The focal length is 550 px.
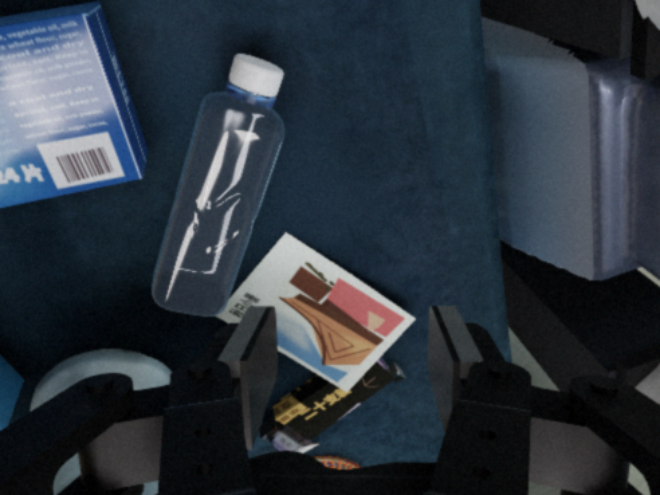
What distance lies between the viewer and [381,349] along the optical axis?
1.636 ft

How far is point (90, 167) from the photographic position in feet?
1.085

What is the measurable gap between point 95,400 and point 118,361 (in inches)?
14.67

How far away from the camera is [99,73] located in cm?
30.6

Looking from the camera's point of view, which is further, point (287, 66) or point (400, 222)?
point (400, 222)

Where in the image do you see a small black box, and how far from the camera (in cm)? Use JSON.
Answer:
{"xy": [309, 413], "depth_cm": 51.9}

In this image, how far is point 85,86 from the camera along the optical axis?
1.010ft

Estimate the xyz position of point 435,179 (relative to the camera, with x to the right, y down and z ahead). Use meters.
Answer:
(0.086, -0.056, 0.445)

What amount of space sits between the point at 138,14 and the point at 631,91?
0.422m

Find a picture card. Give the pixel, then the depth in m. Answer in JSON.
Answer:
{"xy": [333, 337], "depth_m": 0.488}

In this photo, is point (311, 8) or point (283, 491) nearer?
point (283, 491)

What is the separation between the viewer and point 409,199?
45.0 centimetres

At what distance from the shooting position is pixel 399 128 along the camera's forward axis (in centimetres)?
41.6

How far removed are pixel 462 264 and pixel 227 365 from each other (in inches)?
15.94

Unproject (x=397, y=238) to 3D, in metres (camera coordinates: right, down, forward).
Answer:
(0.058, -0.008, 0.466)

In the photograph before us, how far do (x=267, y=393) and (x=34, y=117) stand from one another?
9.80 inches

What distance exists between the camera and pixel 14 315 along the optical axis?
425mm

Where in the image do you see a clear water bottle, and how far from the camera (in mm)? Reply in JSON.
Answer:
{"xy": [235, 116], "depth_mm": 332}

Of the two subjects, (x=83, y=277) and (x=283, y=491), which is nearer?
(x=283, y=491)

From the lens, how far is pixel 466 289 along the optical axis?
0.512 m
